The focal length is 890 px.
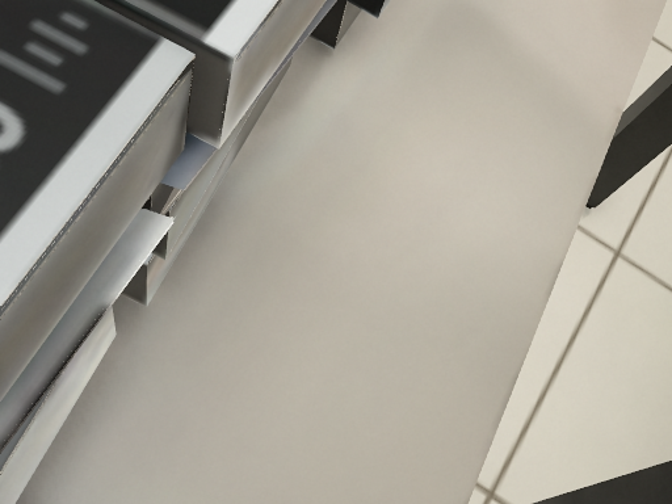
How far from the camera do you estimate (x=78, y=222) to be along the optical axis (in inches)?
3.78

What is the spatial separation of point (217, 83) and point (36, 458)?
81 mm

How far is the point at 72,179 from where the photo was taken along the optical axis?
9.5 cm

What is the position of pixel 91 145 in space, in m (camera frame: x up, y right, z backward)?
(0.012, -0.027, -0.097)

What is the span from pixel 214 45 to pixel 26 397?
4.8 centimetres

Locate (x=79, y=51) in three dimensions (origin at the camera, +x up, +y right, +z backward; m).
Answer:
(0.023, -0.030, -0.103)

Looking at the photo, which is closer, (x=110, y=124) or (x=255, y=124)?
(x=110, y=124)

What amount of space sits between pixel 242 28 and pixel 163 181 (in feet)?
0.098

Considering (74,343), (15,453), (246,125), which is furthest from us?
(246,125)

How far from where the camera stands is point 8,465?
0.460 ft

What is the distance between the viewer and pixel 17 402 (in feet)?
0.352

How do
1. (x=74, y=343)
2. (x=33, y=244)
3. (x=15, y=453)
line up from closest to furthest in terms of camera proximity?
(x=33, y=244)
(x=74, y=343)
(x=15, y=453)

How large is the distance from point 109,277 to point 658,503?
0.333 m

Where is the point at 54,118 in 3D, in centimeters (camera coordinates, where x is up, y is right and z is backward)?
(1.5, -3.1, -9.8)

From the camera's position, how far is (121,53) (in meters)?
0.104

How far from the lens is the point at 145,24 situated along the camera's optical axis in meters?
0.107

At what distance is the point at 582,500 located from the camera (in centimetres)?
45.4

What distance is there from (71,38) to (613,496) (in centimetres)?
38.7

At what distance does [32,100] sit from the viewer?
9.8cm

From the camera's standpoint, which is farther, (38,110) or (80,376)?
(80,376)

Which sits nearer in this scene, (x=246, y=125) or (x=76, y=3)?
(x=76, y=3)

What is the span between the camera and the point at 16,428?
0.345 feet
